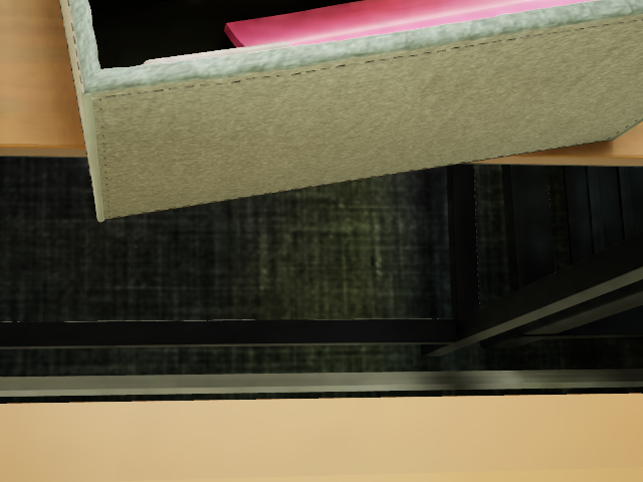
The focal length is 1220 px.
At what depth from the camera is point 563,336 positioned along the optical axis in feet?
3.499

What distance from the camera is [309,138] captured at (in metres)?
0.328

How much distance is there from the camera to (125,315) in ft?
3.682

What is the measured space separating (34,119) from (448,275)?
0.827m

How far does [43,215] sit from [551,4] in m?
0.876

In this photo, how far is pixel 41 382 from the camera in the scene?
1.023 meters

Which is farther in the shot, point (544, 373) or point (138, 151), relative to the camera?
point (544, 373)

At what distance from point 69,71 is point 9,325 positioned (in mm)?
623

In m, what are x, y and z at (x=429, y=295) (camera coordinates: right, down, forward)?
(0.104, 0.053, 1.173)

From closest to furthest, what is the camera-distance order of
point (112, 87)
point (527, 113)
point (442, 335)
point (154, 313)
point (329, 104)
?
1. point (112, 87)
2. point (329, 104)
3. point (527, 113)
4. point (442, 335)
5. point (154, 313)

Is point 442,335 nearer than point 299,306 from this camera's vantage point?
Yes

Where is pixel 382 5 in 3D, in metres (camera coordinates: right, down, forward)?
(0.019, -0.075, 0.387)

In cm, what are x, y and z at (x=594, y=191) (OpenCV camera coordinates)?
(24.3, -4.4, 108.9)

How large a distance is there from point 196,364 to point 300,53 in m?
0.884

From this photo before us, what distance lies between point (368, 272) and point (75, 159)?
0.295 metres

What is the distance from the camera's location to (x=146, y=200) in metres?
0.364

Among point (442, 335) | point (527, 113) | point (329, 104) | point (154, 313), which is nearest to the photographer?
point (329, 104)

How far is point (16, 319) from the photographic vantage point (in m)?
1.106

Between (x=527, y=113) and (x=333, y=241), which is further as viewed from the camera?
(x=333, y=241)

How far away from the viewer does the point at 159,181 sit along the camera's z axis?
34.3 centimetres

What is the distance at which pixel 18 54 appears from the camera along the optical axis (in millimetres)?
387

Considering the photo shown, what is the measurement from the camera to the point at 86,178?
1141mm

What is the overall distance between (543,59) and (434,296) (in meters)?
0.882
